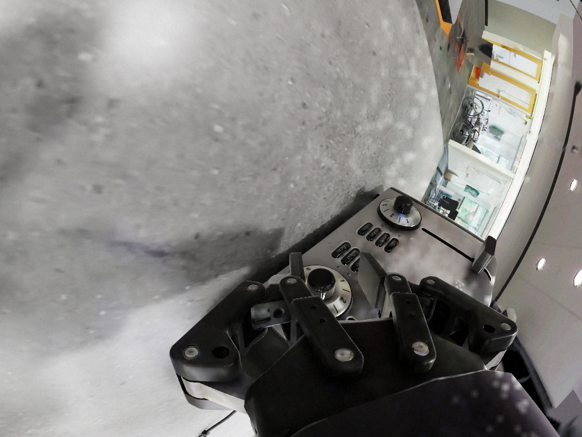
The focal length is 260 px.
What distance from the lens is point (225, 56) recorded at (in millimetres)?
92

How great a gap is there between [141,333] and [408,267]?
0.690ft

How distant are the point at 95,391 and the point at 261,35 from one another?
0.800 feet

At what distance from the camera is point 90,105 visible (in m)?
0.063

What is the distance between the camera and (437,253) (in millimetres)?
215

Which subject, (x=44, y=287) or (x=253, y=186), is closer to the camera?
(x=44, y=287)

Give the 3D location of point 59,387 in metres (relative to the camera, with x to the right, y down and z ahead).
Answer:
(-0.148, 0.106, 0.088)

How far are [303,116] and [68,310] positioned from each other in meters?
0.170

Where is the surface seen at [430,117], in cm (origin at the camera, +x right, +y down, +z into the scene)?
(23.5, -17.1, 36.2)

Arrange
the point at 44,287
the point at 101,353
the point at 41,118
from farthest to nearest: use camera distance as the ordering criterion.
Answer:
the point at 101,353 > the point at 44,287 > the point at 41,118

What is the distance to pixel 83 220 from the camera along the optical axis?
7.9 cm

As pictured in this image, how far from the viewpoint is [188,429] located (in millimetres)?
278

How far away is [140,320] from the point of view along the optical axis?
12.6 cm

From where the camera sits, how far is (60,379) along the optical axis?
8.8 cm

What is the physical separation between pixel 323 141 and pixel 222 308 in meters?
0.132

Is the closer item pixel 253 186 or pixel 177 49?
pixel 177 49

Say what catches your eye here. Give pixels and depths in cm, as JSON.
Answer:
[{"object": "black cable clip", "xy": [206, 432], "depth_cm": 32.5}]

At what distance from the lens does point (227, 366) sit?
6.7 cm
